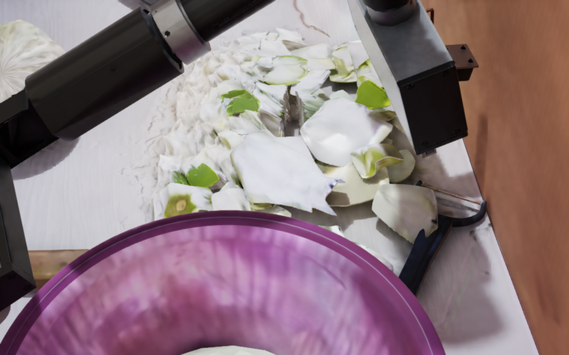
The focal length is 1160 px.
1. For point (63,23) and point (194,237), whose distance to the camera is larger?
point (63,23)
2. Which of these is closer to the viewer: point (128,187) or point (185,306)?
point (185,306)
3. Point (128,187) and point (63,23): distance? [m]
0.233 m
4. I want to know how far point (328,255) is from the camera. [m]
0.856 m
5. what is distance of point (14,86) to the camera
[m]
1.021 m
